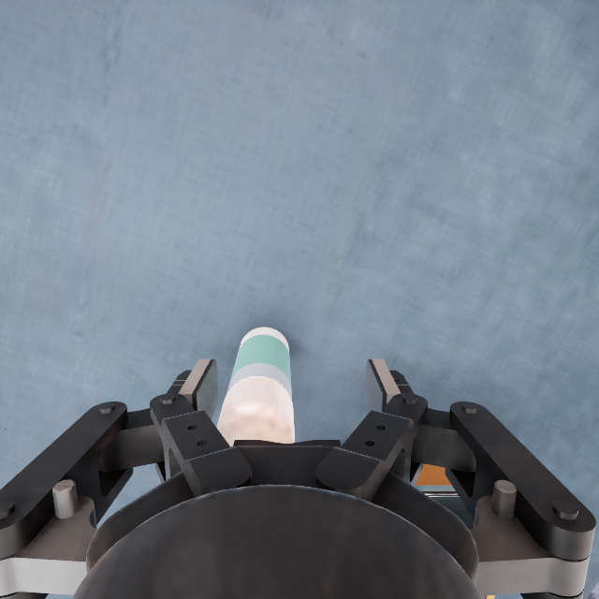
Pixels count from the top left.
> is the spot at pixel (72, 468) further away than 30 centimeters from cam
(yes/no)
no
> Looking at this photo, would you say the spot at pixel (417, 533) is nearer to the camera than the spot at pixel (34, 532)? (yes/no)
yes
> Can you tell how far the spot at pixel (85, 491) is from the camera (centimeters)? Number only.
12.2
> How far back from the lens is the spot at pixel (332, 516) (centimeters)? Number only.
6.4
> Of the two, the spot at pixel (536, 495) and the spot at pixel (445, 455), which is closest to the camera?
spot at pixel (536, 495)
